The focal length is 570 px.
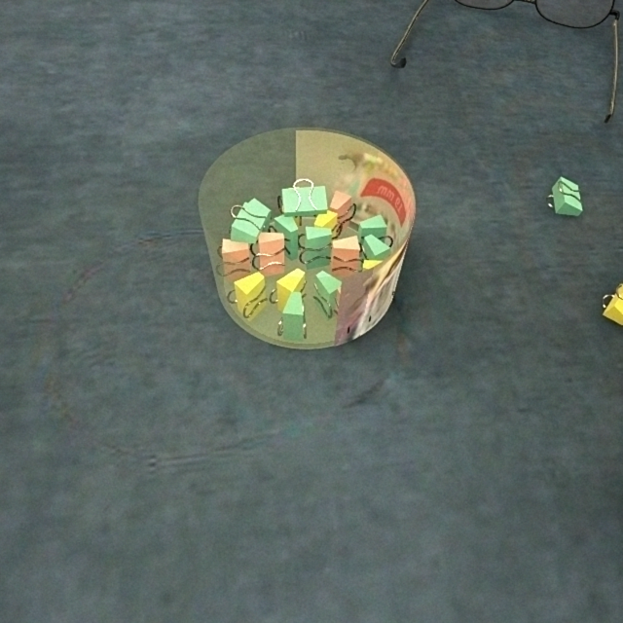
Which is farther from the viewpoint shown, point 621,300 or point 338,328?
point 621,300

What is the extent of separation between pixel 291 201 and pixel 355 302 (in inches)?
2.74

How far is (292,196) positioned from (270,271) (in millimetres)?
38

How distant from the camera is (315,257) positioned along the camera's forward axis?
0.279 m

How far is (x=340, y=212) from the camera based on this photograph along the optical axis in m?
0.287

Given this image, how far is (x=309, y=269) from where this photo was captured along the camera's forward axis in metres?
0.285

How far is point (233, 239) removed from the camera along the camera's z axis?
0.266 metres

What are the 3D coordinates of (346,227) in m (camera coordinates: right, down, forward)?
(0.018, -0.045, 0.302)

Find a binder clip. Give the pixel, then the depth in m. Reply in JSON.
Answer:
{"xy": [313, 245], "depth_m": 0.274}

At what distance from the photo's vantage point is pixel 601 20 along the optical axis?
1.394 ft

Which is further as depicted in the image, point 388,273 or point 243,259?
point 243,259

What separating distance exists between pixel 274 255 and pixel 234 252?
0.066ft

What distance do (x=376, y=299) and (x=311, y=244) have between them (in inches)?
1.86

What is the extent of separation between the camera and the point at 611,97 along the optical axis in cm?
38.0

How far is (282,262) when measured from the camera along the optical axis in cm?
27.9

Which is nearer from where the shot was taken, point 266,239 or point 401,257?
point 401,257

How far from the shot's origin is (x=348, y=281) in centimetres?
22.1

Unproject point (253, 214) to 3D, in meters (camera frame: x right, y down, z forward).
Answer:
(-0.028, -0.046, 0.270)
